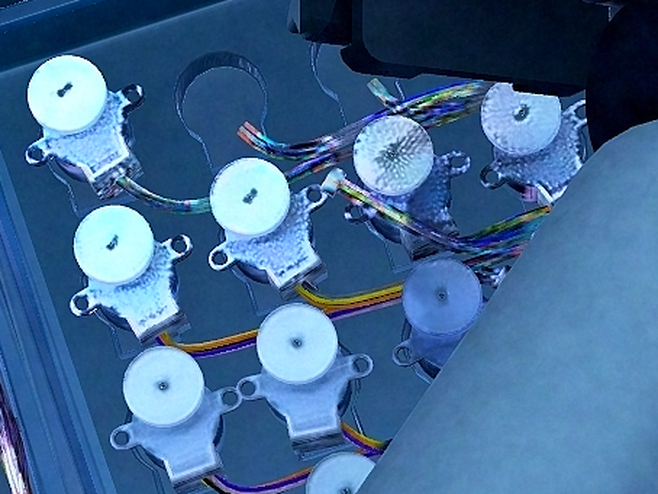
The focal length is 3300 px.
Are the camera and the white component seen at (105, 155) more than 60 cm apart? Reply YES or NO.
Answer: YES.
In terms of distance to the camera, which is greater: the surface at (310, 342) or the surface at (422, 455)? Answer in a sentence.
Answer: The surface at (310, 342) is further away.
Does the surface at (531, 417) lie farther from the camera than the surface at (51, 64)? Reply YES or NO.
Answer: NO.
Looking at this photo, what's the depth of the surface at (651, 433) (centimetres)? Answer in a sentence.
Answer: It's roughly 58.2 cm from the lens.
Estimate the distance from the camera to the surface at (577, 274). Report lengths in centimetres. Tell me briefly.
Answer: 59.9 cm.
Depth estimate for the surface at (657, 25), please. Report lengths in centimetres. Tell me briefly.
Answer: Maybe 64.0 cm.
